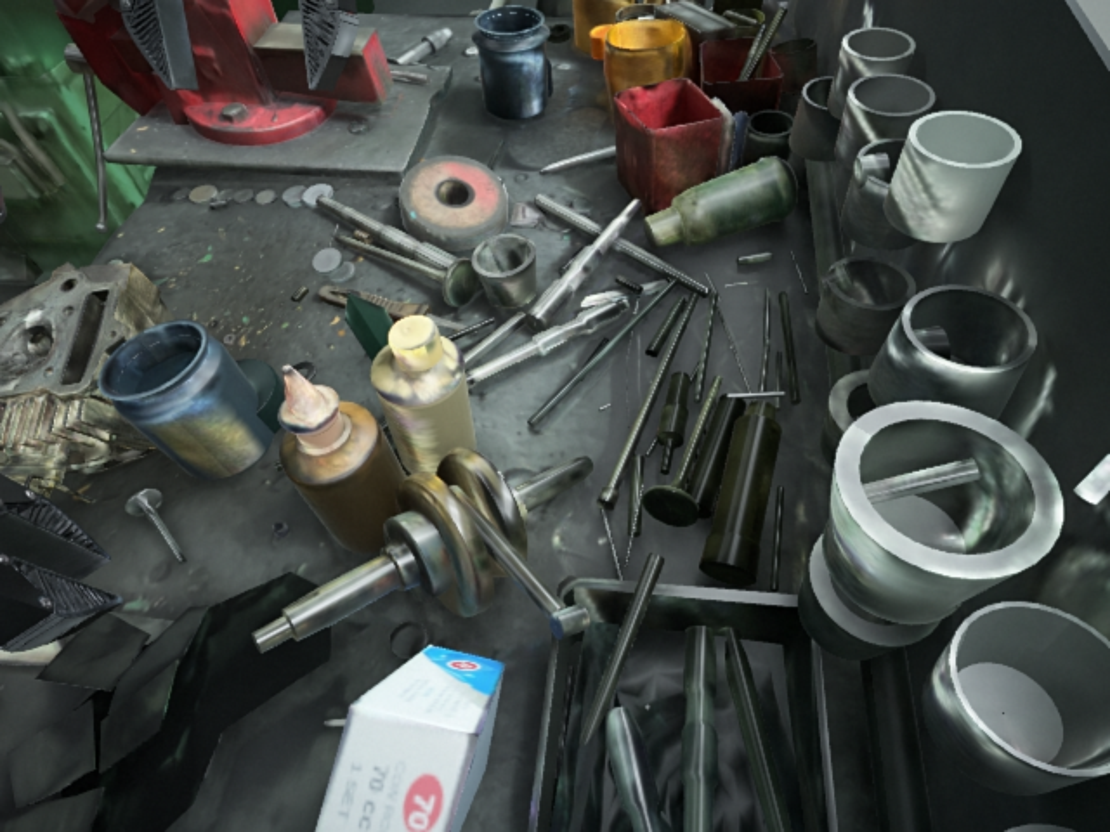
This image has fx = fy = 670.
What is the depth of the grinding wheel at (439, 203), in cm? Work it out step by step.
Actual size ~ 9.8 cm
Edges: (398, 203), (508, 203)
Size in pixels = 508 - 398 = 110 px
Distance from the camera = focal length * actual size / size in pixels = 670 * 9.8 / 110 = 59.7 cm
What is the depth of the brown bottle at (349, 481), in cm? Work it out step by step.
Actual size ~ 5.6 cm
Edges: (307, 504), (396, 457)
Size in pixels = sqrt((396 - 307)**2 + (504 - 457)**2) = 101 px
Distance from the camera = focal length * actual size / size in pixels = 670 * 5.6 / 101 = 37.1 cm
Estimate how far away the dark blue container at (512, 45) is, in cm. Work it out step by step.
Actual size ~ 7.3 cm
Edges: (478, 65), (549, 60)
Size in pixels = sqrt((549 - 478)**2 + (65 - 60)**2) = 71 px
Distance from the camera = focal length * actual size / size in pixels = 670 * 7.3 / 71 = 68.9 cm
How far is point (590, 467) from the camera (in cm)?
44.9
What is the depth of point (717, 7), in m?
0.716
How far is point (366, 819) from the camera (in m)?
0.225
